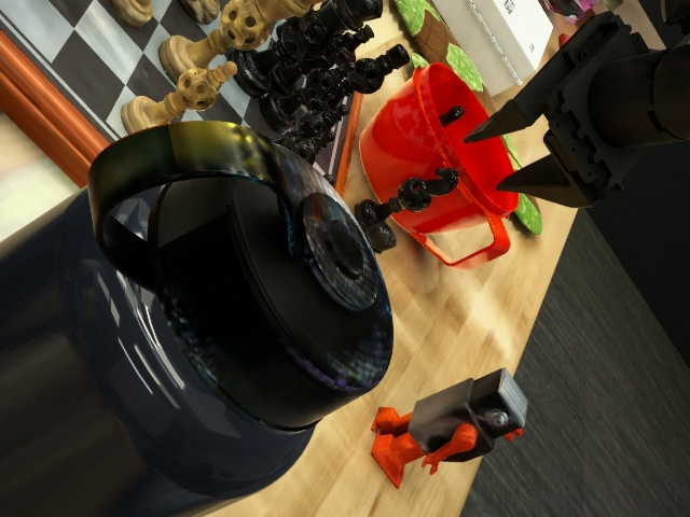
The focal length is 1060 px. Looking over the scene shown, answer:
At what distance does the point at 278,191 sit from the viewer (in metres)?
0.21

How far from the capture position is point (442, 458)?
2.108 feet

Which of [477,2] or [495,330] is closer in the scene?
[495,330]

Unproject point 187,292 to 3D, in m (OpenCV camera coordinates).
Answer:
(-0.034, 0.007, 0.231)

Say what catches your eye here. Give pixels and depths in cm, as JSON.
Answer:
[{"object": "black knight", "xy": [426, 191], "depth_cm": 78.2}, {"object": "black pawn", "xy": [277, 117], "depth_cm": 69.7}, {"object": "tan pawn", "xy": [141, 115], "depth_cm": 55.7}]

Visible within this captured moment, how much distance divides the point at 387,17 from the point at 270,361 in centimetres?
89.7

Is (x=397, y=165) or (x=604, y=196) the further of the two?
(x=397, y=165)

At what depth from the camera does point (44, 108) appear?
515 mm

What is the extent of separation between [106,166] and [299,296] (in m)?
0.06

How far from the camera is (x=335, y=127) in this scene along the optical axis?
0.79 metres

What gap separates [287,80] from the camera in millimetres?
724

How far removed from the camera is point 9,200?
0.49 meters

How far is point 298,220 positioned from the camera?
0.24 m

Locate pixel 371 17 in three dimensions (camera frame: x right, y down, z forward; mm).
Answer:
(16, -150, 661)

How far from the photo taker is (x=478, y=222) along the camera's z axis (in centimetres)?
84.7

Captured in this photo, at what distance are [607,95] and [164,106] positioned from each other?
10.96 inches

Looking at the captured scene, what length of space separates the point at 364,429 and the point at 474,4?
0.71 metres

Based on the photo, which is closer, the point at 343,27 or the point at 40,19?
the point at 40,19
